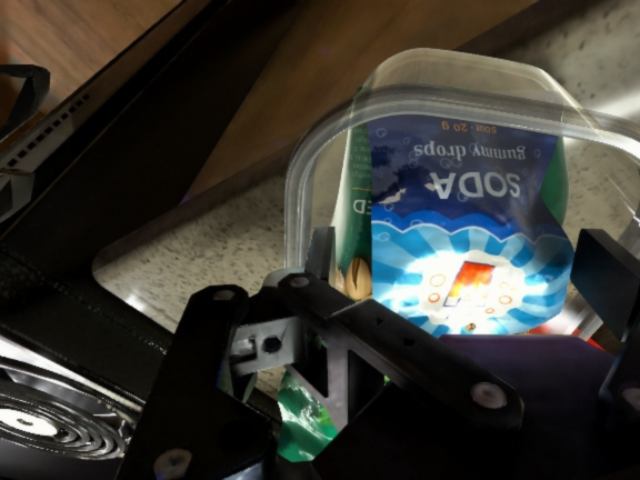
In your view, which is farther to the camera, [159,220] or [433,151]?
[159,220]

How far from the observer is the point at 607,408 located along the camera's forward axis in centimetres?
7.0

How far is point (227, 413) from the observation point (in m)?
0.077

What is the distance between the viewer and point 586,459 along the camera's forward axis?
67 mm

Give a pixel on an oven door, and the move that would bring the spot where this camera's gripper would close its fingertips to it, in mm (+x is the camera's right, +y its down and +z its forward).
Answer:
(88, 108), offset (-257, -117, 251)

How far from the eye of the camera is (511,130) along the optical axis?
6.36 inches

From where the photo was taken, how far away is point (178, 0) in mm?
1068

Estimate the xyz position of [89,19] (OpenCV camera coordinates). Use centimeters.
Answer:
(-56.3, -54.3, 114.8)

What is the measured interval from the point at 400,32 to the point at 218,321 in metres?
0.366

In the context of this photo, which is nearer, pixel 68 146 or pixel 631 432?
pixel 631 432

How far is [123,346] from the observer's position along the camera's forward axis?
373 millimetres

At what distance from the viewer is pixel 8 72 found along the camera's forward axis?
10.0cm

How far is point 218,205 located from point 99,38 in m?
1.129

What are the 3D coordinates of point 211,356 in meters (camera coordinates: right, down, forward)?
(-0.021, 0.023, 0.091)

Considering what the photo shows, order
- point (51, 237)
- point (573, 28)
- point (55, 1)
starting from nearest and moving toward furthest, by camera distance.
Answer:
point (573, 28) < point (51, 237) < point (55, 1)

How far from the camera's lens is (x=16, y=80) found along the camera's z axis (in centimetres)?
132.5

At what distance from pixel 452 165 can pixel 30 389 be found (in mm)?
398

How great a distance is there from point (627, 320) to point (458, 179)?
6.6cm
